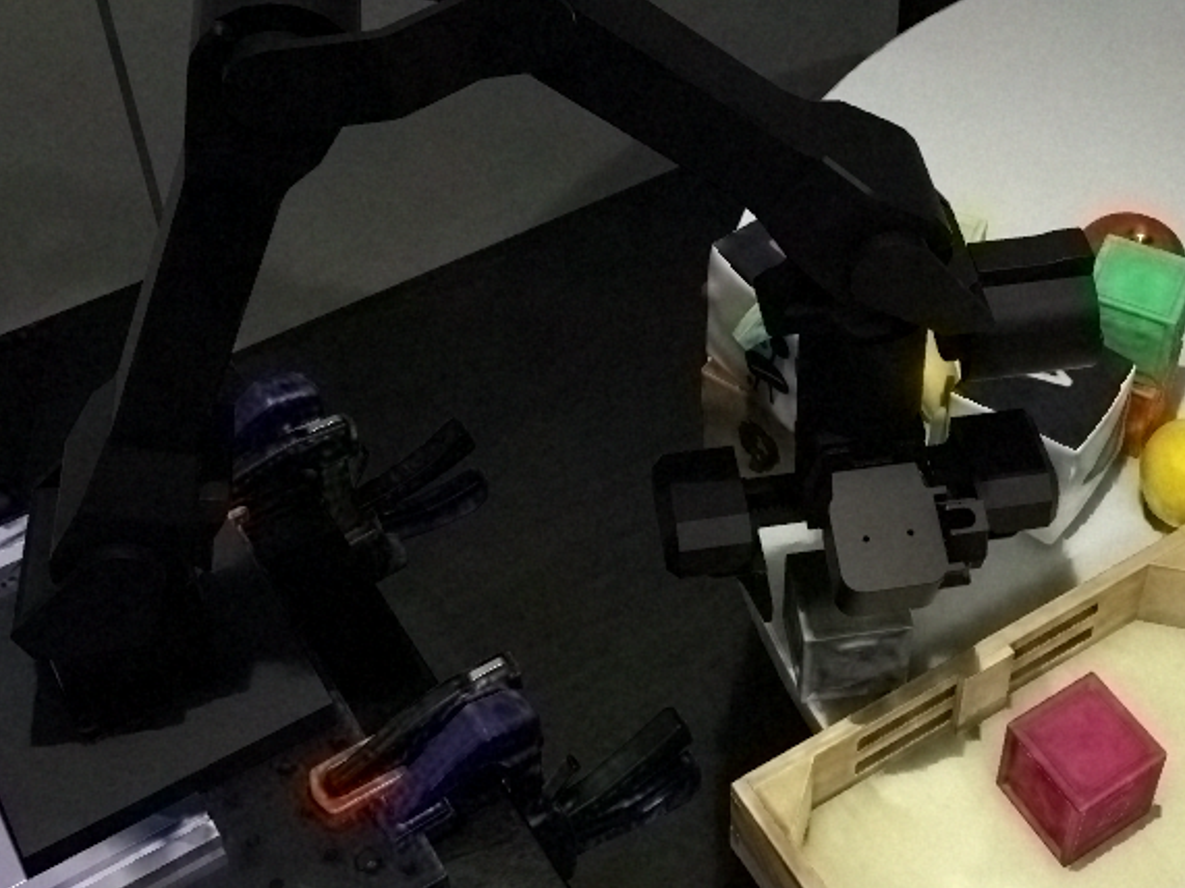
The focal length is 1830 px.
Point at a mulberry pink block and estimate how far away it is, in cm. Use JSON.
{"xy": [1078, 777], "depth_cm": 83.6}
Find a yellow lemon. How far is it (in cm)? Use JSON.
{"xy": [1173, 476], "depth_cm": 99.1}
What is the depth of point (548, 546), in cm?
191.0
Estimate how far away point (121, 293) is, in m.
1.082
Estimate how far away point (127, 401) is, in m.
0.718
